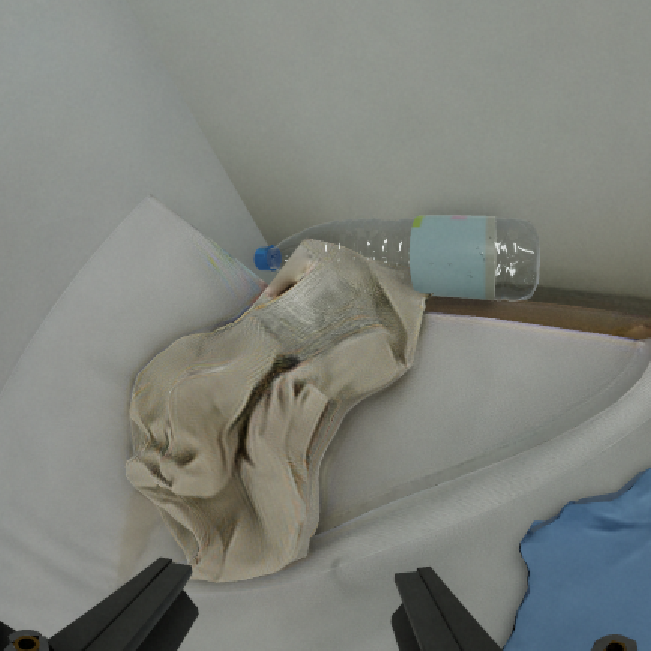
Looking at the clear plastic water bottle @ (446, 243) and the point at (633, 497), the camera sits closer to the point at (633, 497).
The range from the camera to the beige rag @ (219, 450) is 20 cm.
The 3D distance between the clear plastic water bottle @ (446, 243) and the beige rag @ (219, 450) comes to 24 cm.
